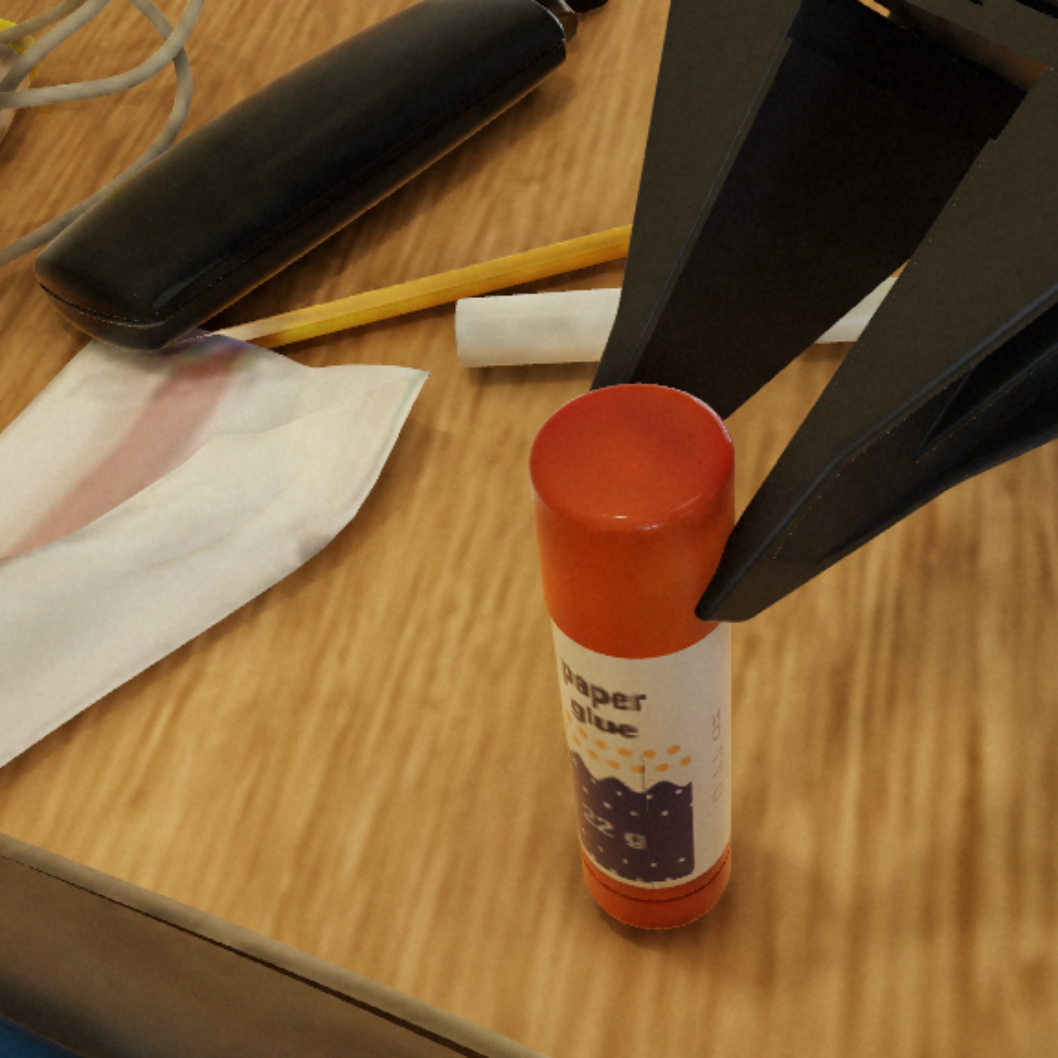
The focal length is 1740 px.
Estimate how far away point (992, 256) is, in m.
0.204
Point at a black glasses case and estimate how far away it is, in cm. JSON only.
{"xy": [311, 162], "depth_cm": 43.4}
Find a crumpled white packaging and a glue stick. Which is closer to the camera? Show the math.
Crumpled white packaging: pixel (68, 496), depth: about 39.6 cm
Glue stick: pixel (651, 816), depth: about 26.5 cm
Depths: 26.5 < 39.6
Answer: glue stick
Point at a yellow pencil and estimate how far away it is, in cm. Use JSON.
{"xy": [539, 267], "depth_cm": 42.4}
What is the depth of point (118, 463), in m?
0.400
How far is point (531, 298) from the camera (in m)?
0.398
